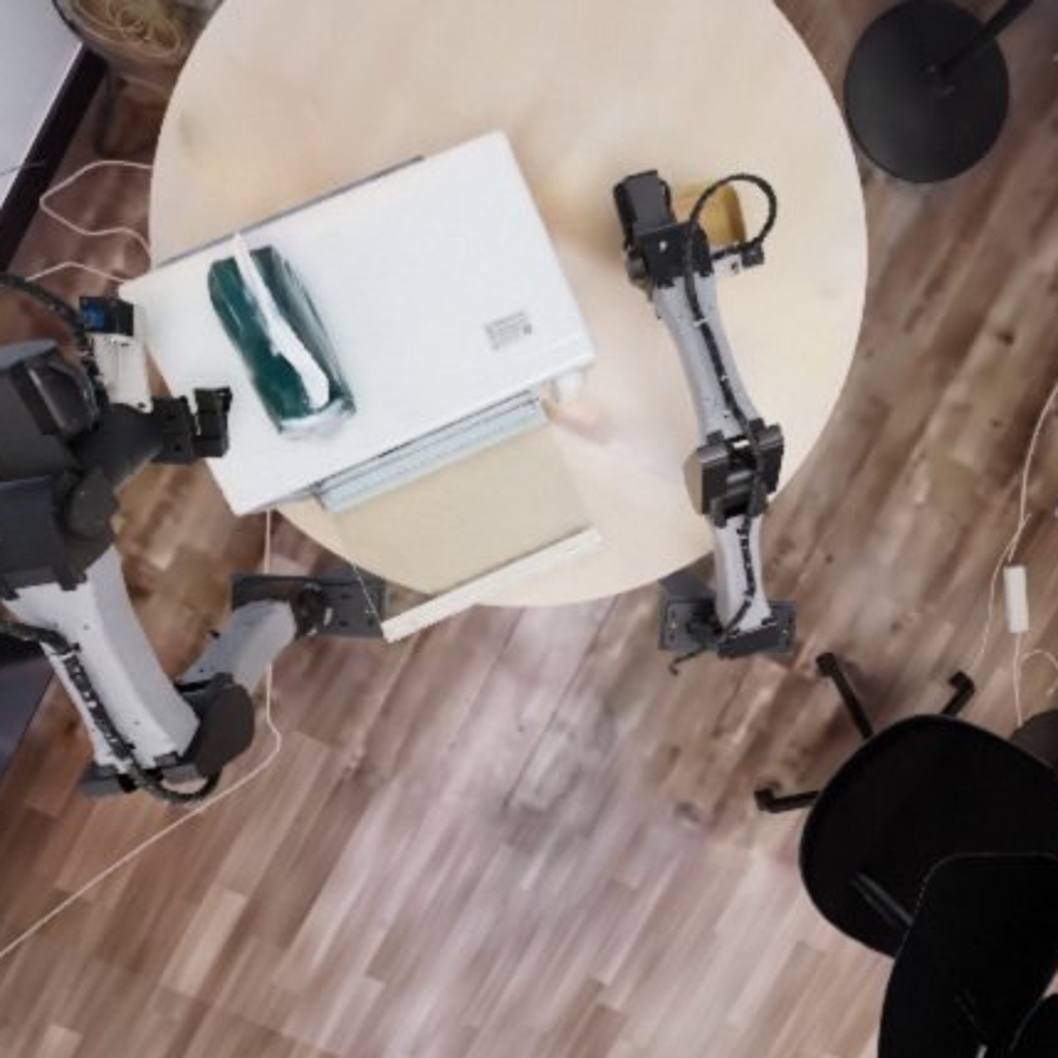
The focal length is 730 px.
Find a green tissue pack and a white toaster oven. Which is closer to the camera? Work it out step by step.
Green tissue pack: pixel (275, 317), depth ~ 63.5 cm
White toaster oven: pixel (458, 470), depth ~ 101.8 cm
Depths: 63.5 < 101.8
Closer: green tissue pack
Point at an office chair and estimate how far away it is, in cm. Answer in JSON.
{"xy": [923, 807], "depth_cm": 150.7}
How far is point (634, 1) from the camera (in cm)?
101.6
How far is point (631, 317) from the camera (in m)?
1.057
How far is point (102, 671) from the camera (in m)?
0.545
